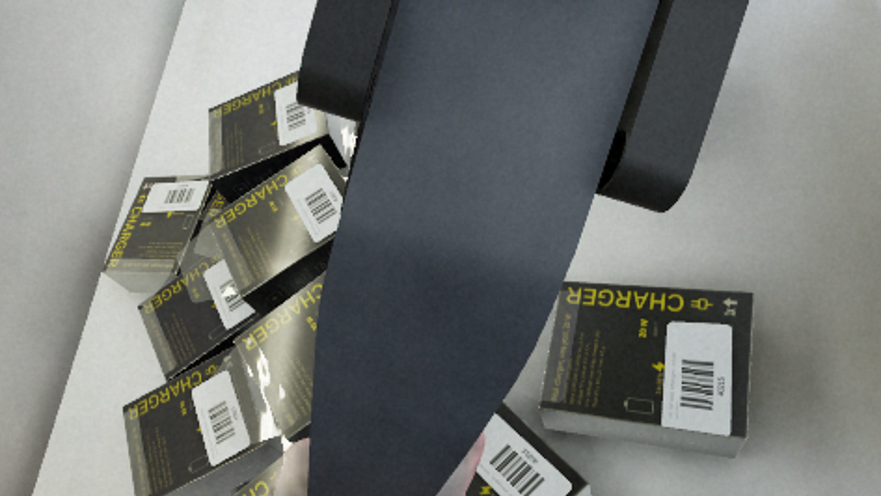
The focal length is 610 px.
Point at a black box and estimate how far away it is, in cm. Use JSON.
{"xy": [691, 385], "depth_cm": 28.4}
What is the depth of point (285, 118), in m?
0.416
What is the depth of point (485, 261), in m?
0.064
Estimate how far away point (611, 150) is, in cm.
6.4
